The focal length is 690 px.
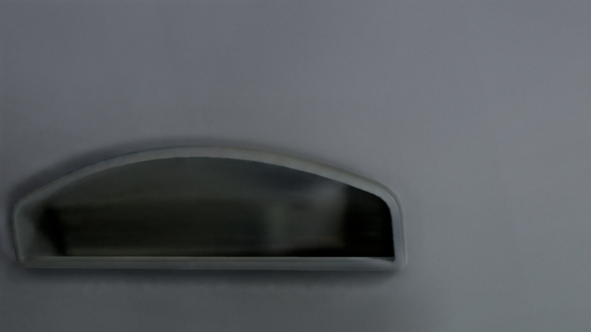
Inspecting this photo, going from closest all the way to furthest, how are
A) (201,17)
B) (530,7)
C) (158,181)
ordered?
(530,7), (201,17), (158,181)

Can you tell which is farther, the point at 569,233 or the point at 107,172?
the point at 107,172

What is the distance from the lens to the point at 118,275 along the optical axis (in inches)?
7.36

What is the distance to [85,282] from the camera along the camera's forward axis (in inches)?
7.52

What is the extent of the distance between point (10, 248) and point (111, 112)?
5.5 cm

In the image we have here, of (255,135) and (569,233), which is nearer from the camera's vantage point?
(569,233)

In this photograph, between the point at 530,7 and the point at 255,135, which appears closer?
the point at 530,7

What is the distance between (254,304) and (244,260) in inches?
0.49

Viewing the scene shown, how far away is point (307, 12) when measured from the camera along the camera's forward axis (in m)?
0.16

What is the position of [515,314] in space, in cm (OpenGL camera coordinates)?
(4.9, -3.3, -15.3)

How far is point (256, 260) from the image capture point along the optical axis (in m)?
0.17

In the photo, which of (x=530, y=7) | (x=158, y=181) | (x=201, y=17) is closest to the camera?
(x=530, y=7)

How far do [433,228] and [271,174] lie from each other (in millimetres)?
43

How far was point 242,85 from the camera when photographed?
0.542 ft

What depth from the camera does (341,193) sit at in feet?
0.56

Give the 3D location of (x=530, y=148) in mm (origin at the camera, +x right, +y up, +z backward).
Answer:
(50, 4, -146)

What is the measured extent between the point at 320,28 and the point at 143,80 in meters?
0.05

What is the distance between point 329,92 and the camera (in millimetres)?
158

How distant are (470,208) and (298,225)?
0.05 meters

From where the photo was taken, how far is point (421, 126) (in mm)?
153

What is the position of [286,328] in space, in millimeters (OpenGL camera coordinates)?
(-2, -41, -173)

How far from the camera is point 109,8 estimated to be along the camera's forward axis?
0.570ft

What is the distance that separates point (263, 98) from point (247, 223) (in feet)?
0.12
